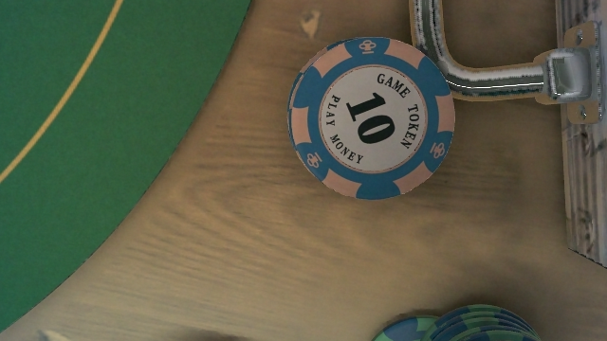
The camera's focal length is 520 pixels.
> The spot at pixel (192,84) and the blue pink poker chip seen at (359,131): which of them is farther from the lens? Format: JSON
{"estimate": "spot at pixel (192,84)"}
> Depth to the spot at pixel (461,331), please. In inches, please. Format: JSON
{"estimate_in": 5.8}
> I'd like the distance from the camera to the blue green poker chip seen at (465,311). In inches, please. Format: JSON
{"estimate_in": 6.1}
> Give the 3D distance separating the blue green poker chip seen at (465,311) and the blue pink poker chip seen at (359,131). In inches, please. Format: JSON
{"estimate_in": 2.7}
> What depth does the camera see the spot at pixel (270,125) at? In inches, please. Format: JSON
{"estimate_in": 6.3}
> How far is it from the spot at pixel (461,331) over to the spot at pixel (303,279)? In inches, please. Format: JSON
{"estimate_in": 1.9}
> What's the depth to the spot at pixel (452,245)? In inches, please. Format: JSON
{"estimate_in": 6.3}
> How far away from the viewer does the spot at pixel (249,274) sit? In inches, please. Format: JSON
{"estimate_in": 6.5}
